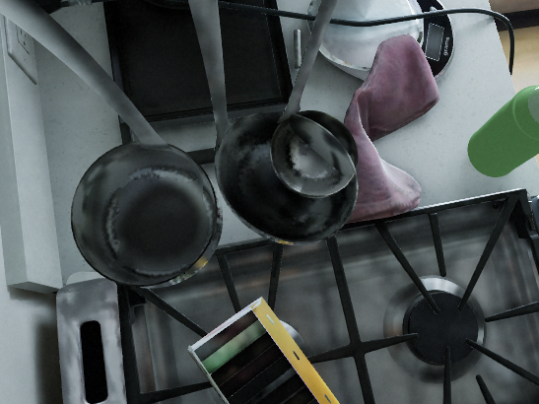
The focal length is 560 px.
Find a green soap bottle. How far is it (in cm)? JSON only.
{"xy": [492, 154], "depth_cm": 69.3}
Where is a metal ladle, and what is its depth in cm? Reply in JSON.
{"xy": [250, 187], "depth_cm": 32.7}
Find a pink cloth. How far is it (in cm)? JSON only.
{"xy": [411, 82], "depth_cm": 72.9}
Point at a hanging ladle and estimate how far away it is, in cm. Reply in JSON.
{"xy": [143, 202], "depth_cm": 32.0}
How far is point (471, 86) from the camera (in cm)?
78.8
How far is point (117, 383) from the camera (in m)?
0.601
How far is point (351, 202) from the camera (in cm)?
30.3
